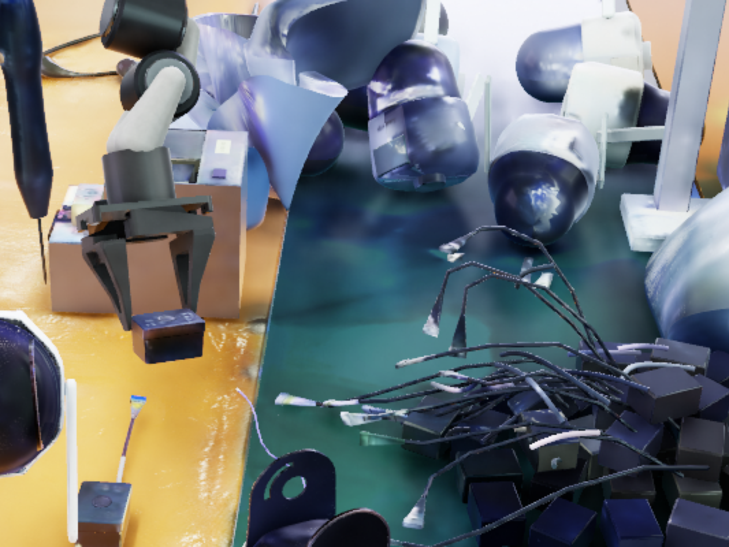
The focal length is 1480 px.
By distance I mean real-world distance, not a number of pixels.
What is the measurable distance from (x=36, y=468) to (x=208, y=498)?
0.503 feet

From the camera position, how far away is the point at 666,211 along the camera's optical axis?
1.72 meters

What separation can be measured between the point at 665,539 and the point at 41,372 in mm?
524

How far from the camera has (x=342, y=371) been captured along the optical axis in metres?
1.43

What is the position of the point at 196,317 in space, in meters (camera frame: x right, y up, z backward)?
(-0.138, -0.036, -1.213)

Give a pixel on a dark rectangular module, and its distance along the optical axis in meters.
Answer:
(664, 391), 1.261 meters

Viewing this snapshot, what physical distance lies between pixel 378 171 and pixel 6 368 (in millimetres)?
760

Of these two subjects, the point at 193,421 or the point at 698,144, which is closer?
the point at 193,421

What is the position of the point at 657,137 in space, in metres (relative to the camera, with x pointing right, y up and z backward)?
(0.353, 0.164, -1.792)

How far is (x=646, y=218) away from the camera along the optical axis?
5.575 ft

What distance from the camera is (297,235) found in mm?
1664

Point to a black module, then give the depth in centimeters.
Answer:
[182,330], 119.6 centimeters

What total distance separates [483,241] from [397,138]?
0.503 ft

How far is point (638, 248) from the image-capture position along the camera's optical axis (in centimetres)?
166.6

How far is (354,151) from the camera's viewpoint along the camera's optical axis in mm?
1876

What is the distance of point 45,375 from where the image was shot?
1046mm

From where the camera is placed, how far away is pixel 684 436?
1258 mm

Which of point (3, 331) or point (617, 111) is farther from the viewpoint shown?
point (617, 111)

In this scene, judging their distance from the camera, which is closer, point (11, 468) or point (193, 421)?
point (11, 468)
